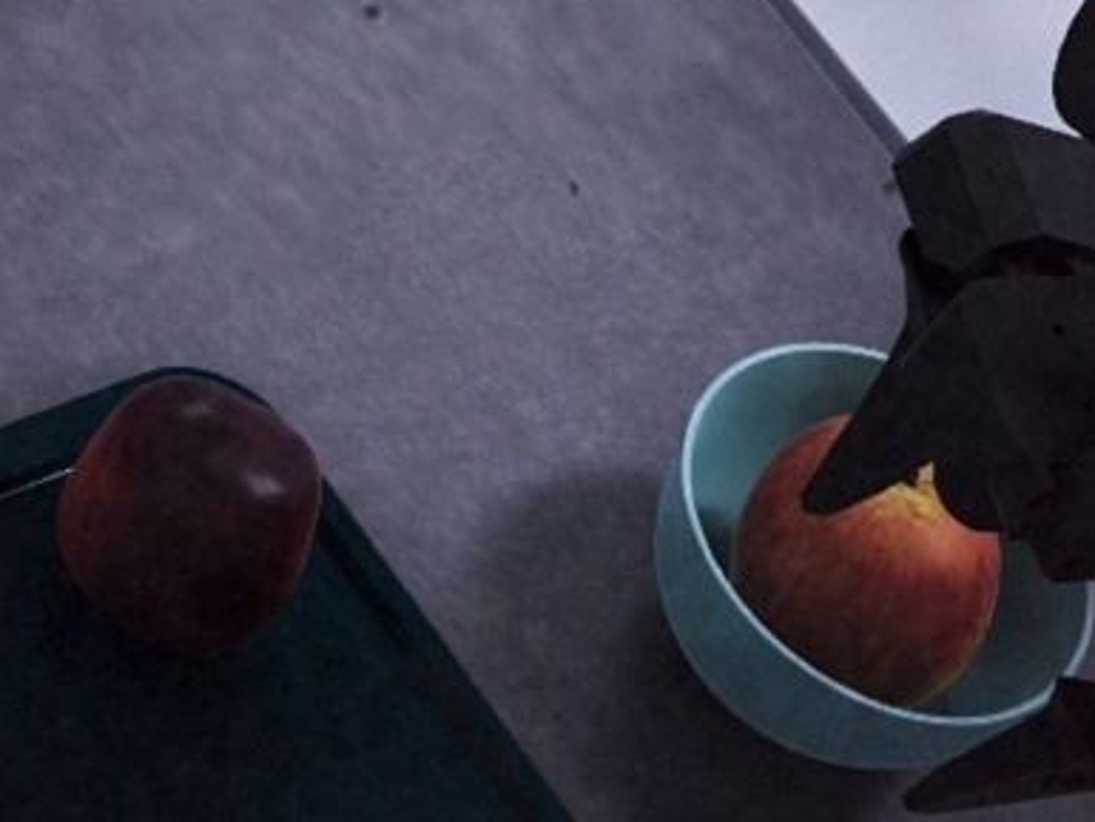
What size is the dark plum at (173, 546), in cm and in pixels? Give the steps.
Actual span ~ 6.5 cm
Endpoints: (130, 634), (248, 398)
Apparent span = sqrt((248 - 130)**2 + (634 - 398)**2) = 264 px
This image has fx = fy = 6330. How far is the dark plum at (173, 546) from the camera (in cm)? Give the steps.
Distance = focal length * actual span / apparent span = 6330 * 6.5 / 264 = 155.9 cm
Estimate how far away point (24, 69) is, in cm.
169.3
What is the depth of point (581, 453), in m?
1.69
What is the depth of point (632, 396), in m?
1.71
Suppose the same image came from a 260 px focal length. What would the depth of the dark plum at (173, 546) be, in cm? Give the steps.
Distance = focal length * actual span / apparent span = 260 * 6.5 / 264 = 6.4 cm
